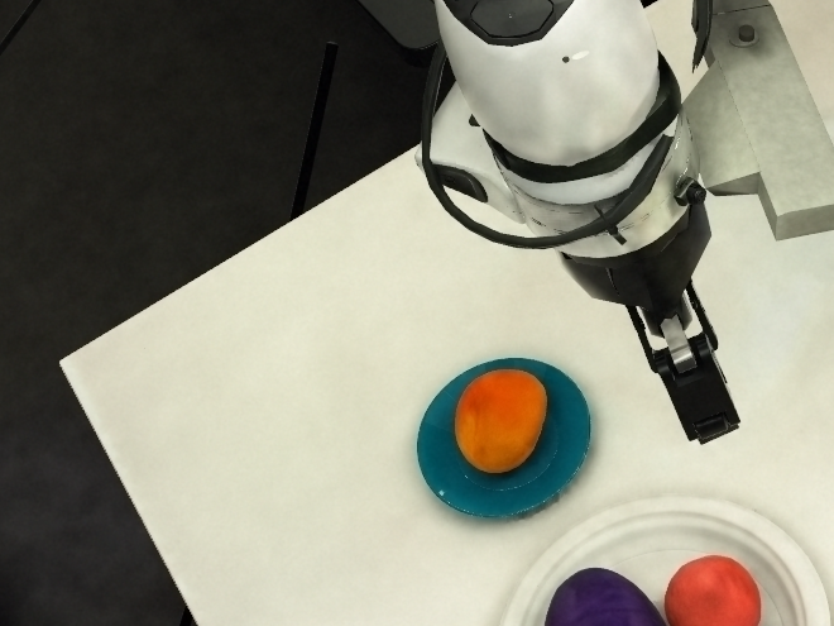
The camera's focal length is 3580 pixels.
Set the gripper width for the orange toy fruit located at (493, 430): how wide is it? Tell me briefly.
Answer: About 0.05 m, judging by the image.
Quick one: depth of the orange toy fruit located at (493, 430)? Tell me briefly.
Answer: Roughly 1.92 m.
